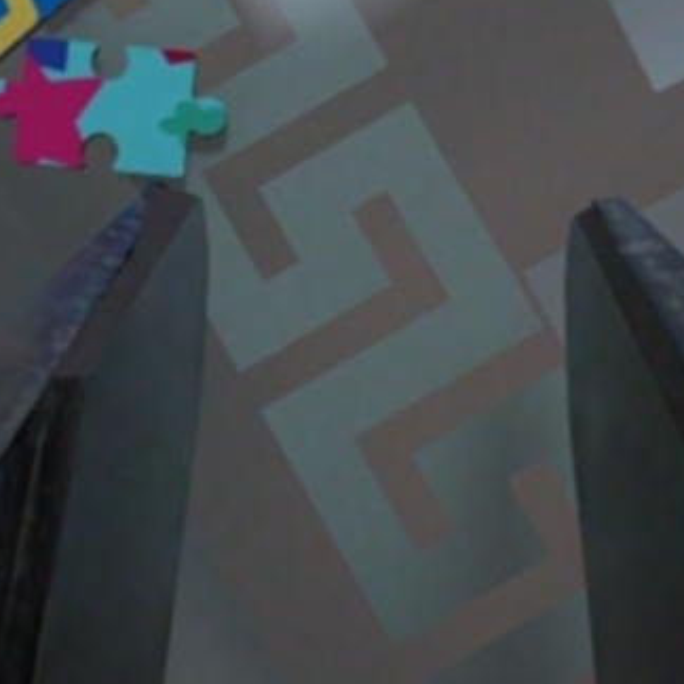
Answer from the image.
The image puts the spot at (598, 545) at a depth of 13.2 centimetres.
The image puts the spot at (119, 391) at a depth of 10.7 centimetres.
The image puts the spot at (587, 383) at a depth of 13.7 centimetres.
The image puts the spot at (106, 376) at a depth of 10.2 centimetres.
